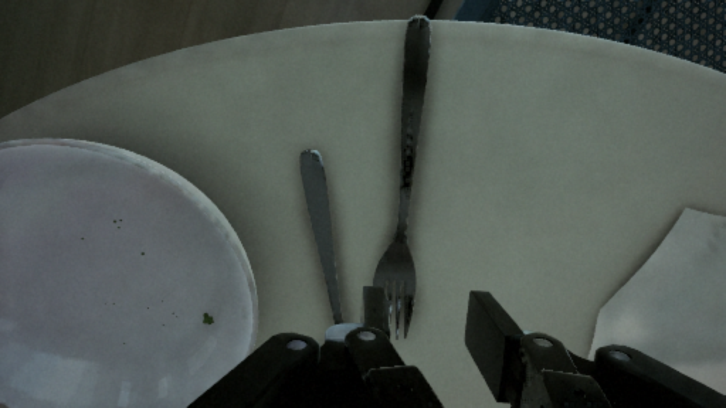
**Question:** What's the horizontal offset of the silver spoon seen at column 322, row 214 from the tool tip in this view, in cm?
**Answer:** 4.3 centimetres left

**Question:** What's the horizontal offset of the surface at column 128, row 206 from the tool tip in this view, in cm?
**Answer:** 15.4 centimetres left

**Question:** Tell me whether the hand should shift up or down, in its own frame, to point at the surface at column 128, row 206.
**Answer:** up

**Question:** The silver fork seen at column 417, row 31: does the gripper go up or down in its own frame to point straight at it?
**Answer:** up

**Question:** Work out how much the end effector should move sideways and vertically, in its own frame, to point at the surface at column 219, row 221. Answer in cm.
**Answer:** 9.0 centimetres left; 2.2 centimetres up

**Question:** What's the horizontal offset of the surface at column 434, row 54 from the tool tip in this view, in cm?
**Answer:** 1.9 centimetres right

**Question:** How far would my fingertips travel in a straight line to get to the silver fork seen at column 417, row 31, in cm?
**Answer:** approx. 14.7 centimetres

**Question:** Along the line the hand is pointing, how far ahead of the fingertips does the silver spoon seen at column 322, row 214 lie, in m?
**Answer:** approx. 0.108 metres

